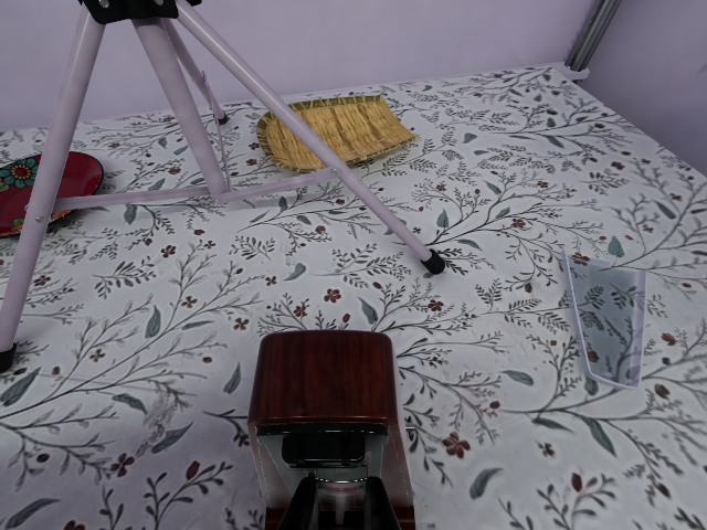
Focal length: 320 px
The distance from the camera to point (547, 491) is 23.0 cm.
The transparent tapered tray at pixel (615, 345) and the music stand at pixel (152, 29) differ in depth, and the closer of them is the music stand.
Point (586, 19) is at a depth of 61.2 cm.
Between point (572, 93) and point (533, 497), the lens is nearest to point (533, 497).
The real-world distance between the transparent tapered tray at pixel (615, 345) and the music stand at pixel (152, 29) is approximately 44.6 cm.
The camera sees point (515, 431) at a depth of 25.3 cm.
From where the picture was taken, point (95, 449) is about 24.6 cm away.
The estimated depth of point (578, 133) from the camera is 50.0 cm.
